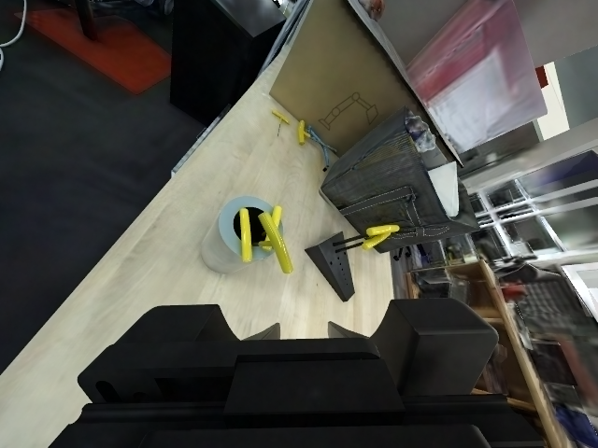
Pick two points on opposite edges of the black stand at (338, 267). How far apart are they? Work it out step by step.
True span ≈ 19.9 cm
Edge pixels: (323, 239), (353, 295)
Span in pixels = √((353 − 323)² + (295 − 239)²) = 64 px
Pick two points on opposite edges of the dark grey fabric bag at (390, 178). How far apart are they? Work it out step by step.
True span ≈ 41.4 cm
Edge pixels: (360, 140), (439, 239)
Span in pixels = √((439 − 360)² + (239 − 140)²) = 127 px
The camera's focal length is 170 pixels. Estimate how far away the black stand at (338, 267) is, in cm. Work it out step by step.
Distance from the camera = focal length × true span ÷ span in pixels = 170 × 19.9 ÷ 64 = 52.9 cm
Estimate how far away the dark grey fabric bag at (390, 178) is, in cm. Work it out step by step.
Distance from the camera = focal length × true span ÷ span in pixels = 170 × 41.4 ÷ 127 = 55.4 cm
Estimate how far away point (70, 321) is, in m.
0.229
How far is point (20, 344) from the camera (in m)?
0.662
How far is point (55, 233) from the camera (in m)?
0.806
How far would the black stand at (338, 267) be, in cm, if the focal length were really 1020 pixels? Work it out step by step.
Distance from the camera = focal length × true span ÷ span in pixels = 1020 × 19.9 ÷ 64 = 317.2 cm
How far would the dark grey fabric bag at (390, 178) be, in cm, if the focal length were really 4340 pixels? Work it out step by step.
Distance from the camera = focal length × true span ÷ span in pixels = 4340 × 41.4 ÷ 127 = 1414.8 cm
